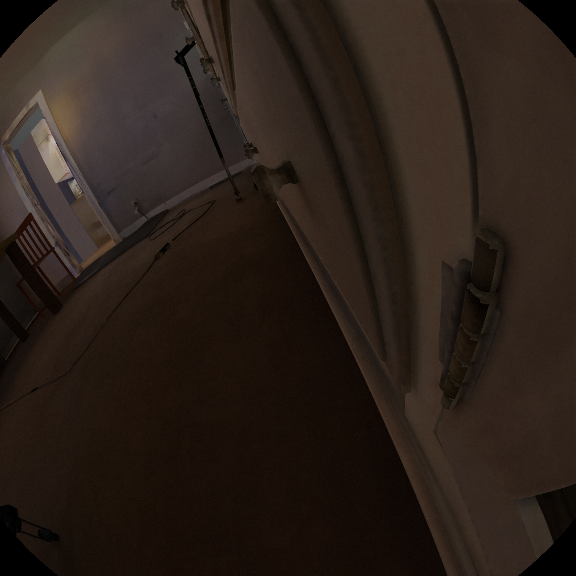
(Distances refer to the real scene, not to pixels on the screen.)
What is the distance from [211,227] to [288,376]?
2.979 feet

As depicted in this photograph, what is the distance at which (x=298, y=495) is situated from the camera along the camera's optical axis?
21.1 centimetres

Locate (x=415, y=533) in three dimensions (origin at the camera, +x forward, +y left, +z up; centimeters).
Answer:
(13.5, -11.9, -22.9)

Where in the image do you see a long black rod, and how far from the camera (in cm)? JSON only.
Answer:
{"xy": [194, 89], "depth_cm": 89.0}

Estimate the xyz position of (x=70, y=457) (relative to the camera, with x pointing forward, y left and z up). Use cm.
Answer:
(33.3, 49.7, -38.8)

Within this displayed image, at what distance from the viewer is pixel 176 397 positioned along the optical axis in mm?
388

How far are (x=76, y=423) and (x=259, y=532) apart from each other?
55.9cm

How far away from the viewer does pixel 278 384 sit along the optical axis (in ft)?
1.12

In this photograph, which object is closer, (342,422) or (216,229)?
(342,422)

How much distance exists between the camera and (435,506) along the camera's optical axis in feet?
0.42

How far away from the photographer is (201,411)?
34.9 cm

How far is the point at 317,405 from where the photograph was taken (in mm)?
295

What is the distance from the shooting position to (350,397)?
0.28 metres

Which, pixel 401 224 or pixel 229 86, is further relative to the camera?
pixel 229 86

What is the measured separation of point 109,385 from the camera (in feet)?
1.60

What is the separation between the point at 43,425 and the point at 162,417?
0.62 meters

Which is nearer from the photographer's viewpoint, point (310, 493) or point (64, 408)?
point (310, 493)
